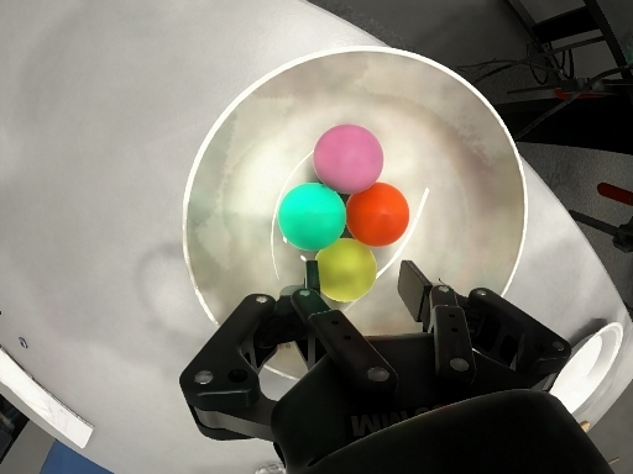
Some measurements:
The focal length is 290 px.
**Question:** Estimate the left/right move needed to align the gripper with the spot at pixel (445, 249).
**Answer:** right: 63 millimetres

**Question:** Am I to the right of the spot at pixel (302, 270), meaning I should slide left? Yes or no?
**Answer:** yes

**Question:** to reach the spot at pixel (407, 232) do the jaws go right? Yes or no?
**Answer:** yes

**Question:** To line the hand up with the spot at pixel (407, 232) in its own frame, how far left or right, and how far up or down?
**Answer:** right: 39 millimetres / up: 17 millimetres

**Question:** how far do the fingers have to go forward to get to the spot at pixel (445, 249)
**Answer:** 11 millimetres

